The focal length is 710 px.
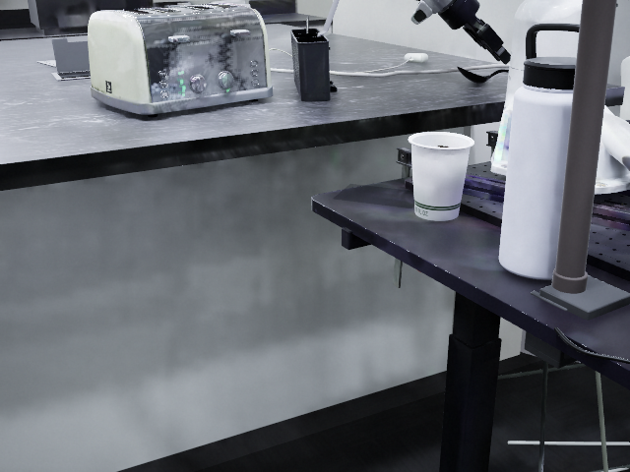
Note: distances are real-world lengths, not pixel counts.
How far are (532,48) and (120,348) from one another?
1283mm

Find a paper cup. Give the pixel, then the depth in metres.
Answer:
(445,197), 0.971 metres

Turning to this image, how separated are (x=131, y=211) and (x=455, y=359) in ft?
2.666

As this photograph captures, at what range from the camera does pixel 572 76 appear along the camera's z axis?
726 millimetres

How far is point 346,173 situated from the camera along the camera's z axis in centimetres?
184.9

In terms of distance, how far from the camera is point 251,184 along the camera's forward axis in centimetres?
173.8

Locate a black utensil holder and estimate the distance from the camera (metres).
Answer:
[309,83], 1.346 metres

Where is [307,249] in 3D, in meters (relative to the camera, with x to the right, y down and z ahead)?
(-0.019, 0.035, 1.872)

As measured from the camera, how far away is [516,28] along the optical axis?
3.216ft

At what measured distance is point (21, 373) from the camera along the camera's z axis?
1636 mm

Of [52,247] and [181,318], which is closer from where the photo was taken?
[52,247]

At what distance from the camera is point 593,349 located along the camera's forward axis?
2.186 ft

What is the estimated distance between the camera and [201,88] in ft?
4.133

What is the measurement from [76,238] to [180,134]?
584 millimetres

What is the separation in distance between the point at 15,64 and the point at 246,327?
3.141ft

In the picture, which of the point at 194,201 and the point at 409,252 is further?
the point at 194,201

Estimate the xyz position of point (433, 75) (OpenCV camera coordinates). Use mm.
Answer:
(273, -371, 1632)

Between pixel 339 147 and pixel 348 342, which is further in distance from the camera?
pixel 348 342

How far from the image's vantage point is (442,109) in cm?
127.7
